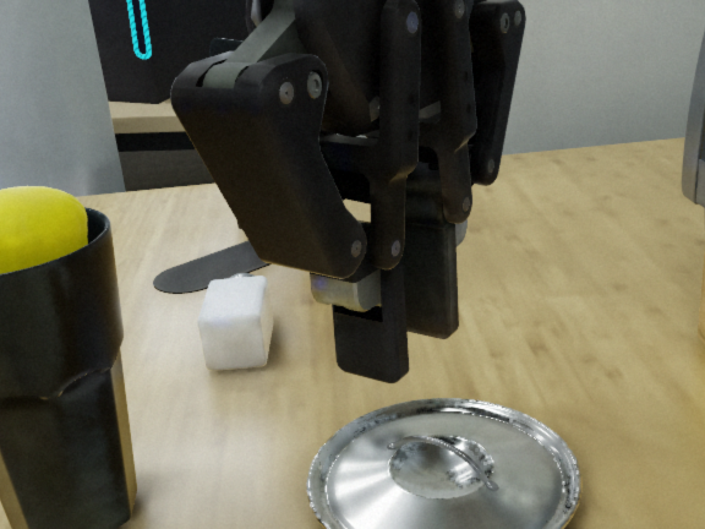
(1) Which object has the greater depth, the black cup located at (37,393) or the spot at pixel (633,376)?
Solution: the spot at pixel (633,376)
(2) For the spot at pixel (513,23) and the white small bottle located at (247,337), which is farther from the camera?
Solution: the white small bottle located at (247,337)
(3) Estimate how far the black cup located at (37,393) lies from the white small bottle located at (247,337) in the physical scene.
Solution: approx. 16.8 cm
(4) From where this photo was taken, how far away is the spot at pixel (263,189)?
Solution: approx. 19.4 cm
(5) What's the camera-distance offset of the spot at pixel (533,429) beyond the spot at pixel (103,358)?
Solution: approx. 7.0 cm
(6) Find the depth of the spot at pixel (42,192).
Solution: approx. 31.3 cm
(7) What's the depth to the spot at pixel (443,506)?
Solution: approx. 34.8 cm
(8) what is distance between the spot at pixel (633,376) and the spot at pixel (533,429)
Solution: approx. 7.6 cm
